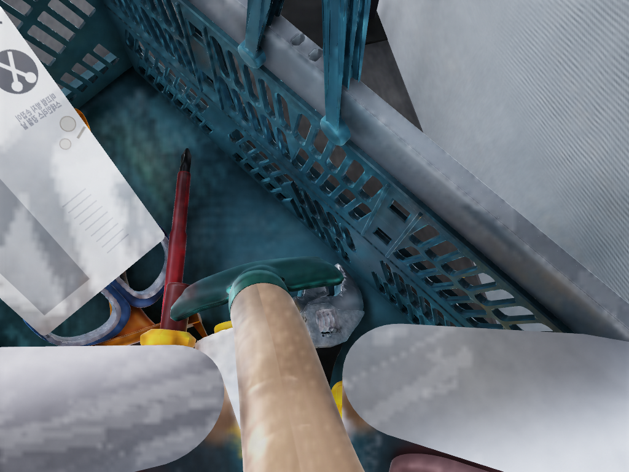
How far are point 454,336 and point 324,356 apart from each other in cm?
16.6

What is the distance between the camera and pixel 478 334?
86 millimetres

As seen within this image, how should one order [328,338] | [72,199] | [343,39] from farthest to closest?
[328,338], [72,199], [343,39]

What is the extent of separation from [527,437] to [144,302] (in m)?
0.223

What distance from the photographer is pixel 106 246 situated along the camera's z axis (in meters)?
0.235

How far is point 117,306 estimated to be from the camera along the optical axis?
0.250m

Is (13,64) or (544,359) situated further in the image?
(13,64)

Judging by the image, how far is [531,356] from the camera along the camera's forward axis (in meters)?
0.082

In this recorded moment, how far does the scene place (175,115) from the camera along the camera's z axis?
0.311 m

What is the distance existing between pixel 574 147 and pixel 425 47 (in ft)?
0.439

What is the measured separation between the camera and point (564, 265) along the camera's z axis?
0.461ft

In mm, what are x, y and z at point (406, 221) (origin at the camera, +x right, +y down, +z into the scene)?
(35, -5, 184)

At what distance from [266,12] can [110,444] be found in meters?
0.123

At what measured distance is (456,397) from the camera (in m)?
0.078

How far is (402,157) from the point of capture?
15.8 centimetres

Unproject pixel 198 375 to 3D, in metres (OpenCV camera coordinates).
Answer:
(-0.020, 0.023, 0.082)

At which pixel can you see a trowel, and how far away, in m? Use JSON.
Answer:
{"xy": [304, 424], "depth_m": 0.072}

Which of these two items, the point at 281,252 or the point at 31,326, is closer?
the point at 31,326
